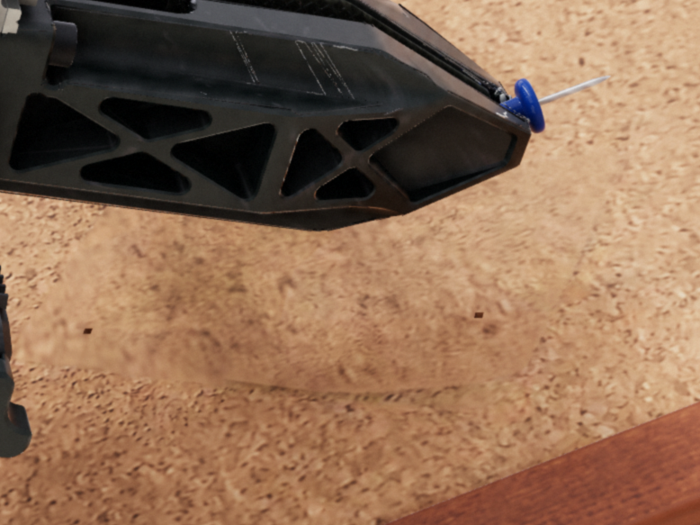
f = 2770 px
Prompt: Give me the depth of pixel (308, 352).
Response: 40.1 cm.

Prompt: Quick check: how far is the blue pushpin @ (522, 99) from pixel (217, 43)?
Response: 5.0 cm.

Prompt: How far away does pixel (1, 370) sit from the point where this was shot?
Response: 31.4 cm.

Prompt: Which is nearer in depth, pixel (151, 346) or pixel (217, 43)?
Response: Pixel (217, 43).

